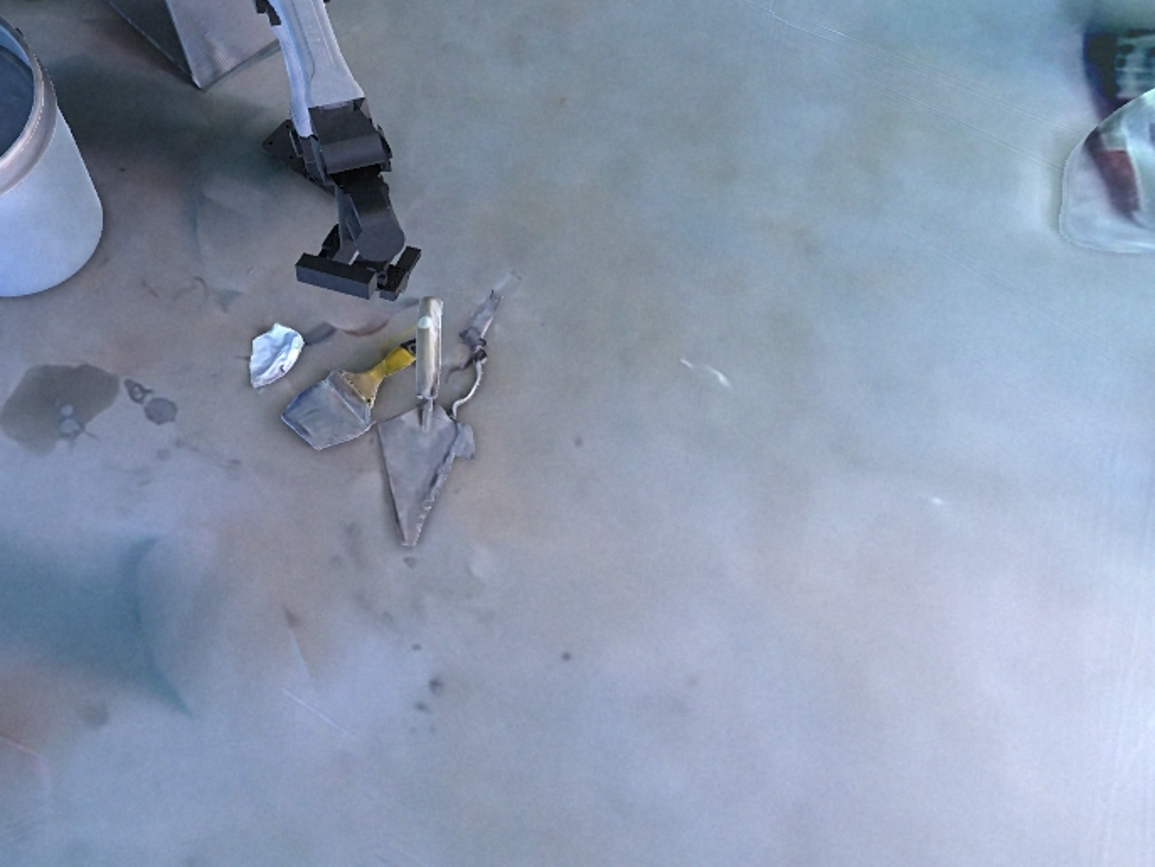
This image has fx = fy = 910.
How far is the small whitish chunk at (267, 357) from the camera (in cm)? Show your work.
True size ≈ 8.9 cm
Opposite edges: (250, 371), (299, 333)
Size in pixels = √((299 − 250)² + (371 − 333)²) = 62 px
Distance from the camera = focal length × true size ÷ size in pixels = 910 × 8.9 ÷ 62 = 130.6 cm
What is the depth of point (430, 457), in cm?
137.0
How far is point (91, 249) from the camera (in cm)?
134.8
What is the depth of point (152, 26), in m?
1.468
